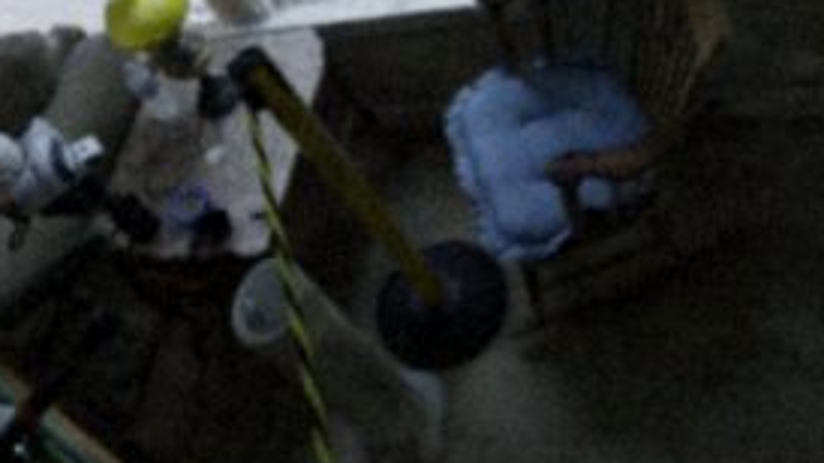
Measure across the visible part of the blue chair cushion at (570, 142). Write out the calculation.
Real size ~ 42.4 cm
Endpoints: (460, 185), (642, 115)
Size in pixels = sqrt((642 - 460)**2 + (185 - 115)**2) = 195 px
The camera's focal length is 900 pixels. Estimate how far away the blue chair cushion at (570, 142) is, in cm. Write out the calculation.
Depth = focal length * real size / size in pixels = 900 * 42.4 / 195 = 195.7 cm
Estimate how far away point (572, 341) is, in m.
2.088
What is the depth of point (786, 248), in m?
1.937
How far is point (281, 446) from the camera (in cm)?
231.2
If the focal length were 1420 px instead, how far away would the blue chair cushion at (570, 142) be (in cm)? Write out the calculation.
Depth = focal length * real size / size in pixels = 1420 * 42.4 / 195 = 308.8 cm
